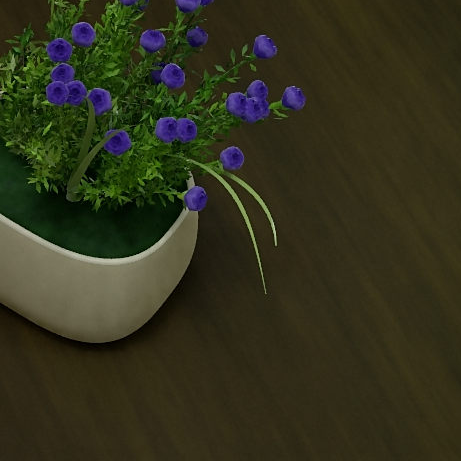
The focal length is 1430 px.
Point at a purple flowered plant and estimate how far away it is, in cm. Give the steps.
Pixel: (105, 197)
Opposite edges: (106, 4), (106, 342)
Apparent size = 342 - 4 = 338 px
Real size ~ 14.6 cm
Distance = focal length * real size / apparent size = 1430 * 14.6 / 338 = 61.8 cm
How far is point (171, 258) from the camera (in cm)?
61.7
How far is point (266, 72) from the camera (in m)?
0.749
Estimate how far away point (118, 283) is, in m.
0.601
